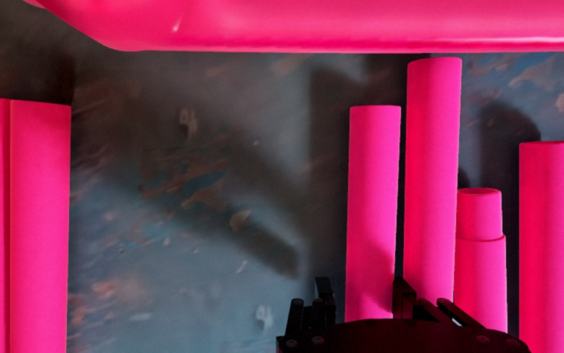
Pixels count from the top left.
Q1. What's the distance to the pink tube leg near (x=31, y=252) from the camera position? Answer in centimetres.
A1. 17.9

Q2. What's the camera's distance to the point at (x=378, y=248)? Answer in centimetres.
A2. 18.1

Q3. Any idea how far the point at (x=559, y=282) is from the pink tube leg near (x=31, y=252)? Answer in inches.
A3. 10.7

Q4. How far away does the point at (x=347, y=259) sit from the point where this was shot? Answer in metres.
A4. 0.193

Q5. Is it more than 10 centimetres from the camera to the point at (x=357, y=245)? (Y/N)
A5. Y

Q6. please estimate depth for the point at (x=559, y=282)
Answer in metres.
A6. 0.185

